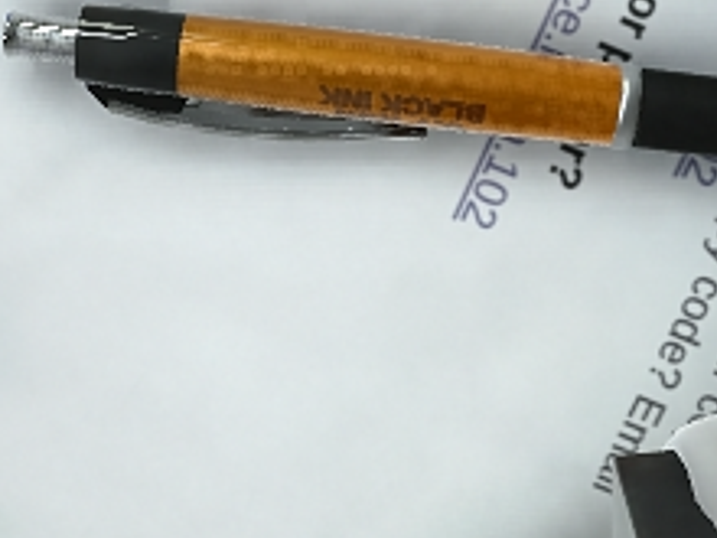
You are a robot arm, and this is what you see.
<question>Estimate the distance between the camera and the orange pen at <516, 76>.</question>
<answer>223 millimeters</answer>
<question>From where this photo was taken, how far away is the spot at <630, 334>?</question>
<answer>245 millimeters</answer>
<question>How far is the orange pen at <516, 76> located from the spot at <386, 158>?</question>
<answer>26 millimeters</answer>
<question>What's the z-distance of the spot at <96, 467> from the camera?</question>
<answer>254 millimeters</answer>
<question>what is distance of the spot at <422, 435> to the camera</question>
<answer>251 millimeters</answer>
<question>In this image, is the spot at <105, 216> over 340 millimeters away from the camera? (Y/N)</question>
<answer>N</answer>
